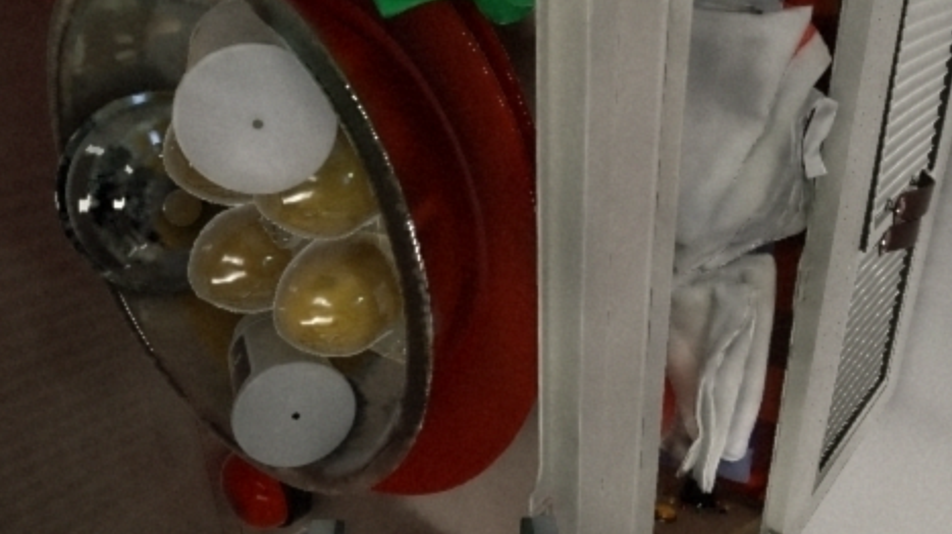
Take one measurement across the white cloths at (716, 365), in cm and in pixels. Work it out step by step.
True size ≈ 15.2 cm
Edge pixels: (705, 490), (726, 262)
Apparent size = √((726 - 705)² + (490 - 262)²) = 229 px
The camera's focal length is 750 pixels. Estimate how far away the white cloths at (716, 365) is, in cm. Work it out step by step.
Depth = focal length · true size / apparent size = 750 · 15.2 / 229 = 49.8 cm
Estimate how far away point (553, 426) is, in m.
0.25
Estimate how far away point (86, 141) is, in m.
0.29
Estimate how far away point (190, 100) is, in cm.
19.9
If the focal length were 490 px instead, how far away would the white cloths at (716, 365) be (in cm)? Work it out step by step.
Depth = focal length · true size / apparent size = 490 · 15.2 / 229 = 32.5 cm
